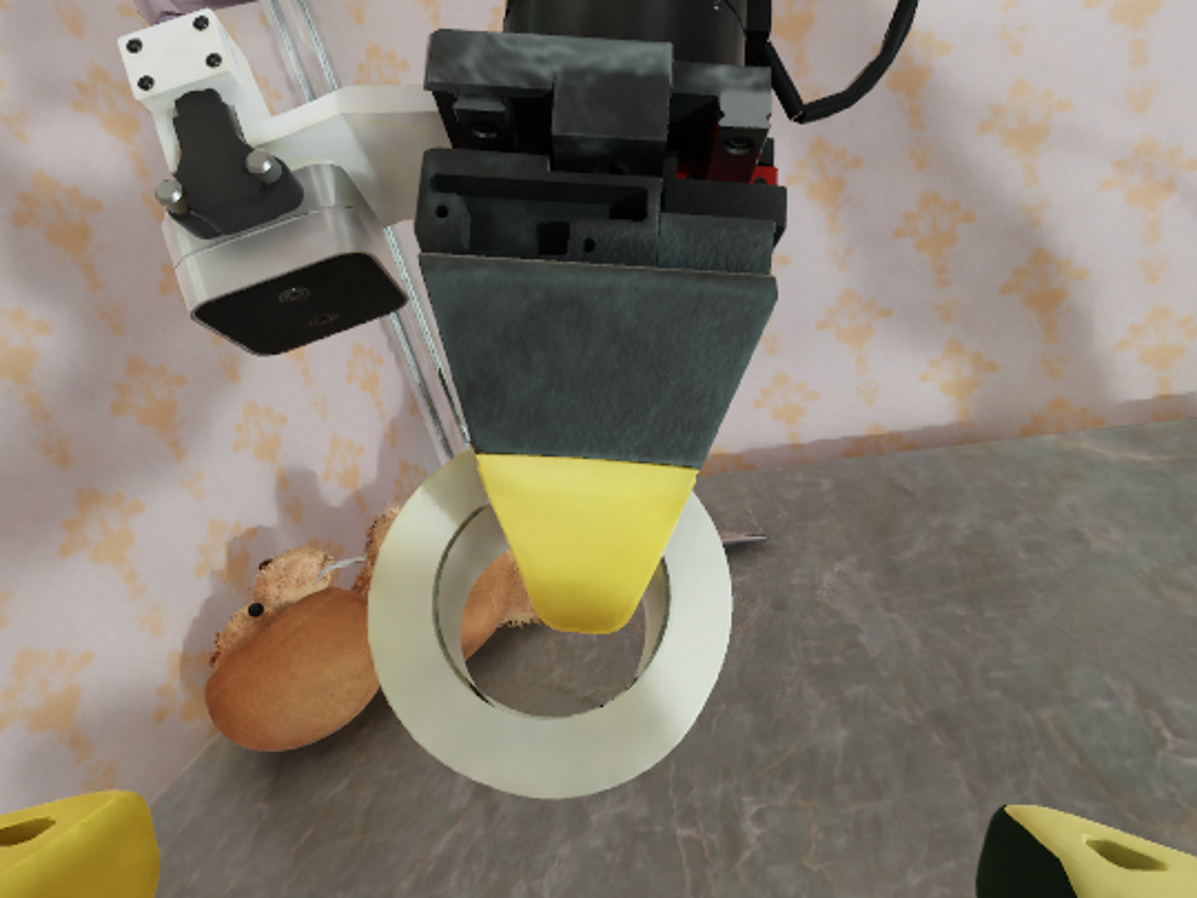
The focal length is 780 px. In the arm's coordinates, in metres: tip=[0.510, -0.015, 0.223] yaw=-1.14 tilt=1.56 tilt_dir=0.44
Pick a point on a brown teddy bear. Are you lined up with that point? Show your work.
Brown teddy bear: pixel (262, 684)
Spot straight below the gripper: below the picture
Offset right in the picture ≈ -0.241 m
Offset up in the picture ≈ 0.297 m
Picture right, in the arm's axes = (cos(yaw), sin(yaw)) = (cos(-1.14), sin(-1.14)) = (0.418, -0.909)
Picture up, in the arm's axes = (-sin(yaw), cos(yaw)) = (0.909, 0.418)
Move = offset right × picture right + offset up × picture up = -0.241 × (0.418, -0.909) + 0.297 × (0.909, 0.418) = (0.169, 0.343) m
Target = tip + move = (0.510, -0.015) + (0.169, 0.343) = (0.679, 0.328) m
Distance to move = √(0.169² + 0.343²) = 0.382 m
Lined up (within 0.02 m)? 0.382 ≥ 0.02, so no
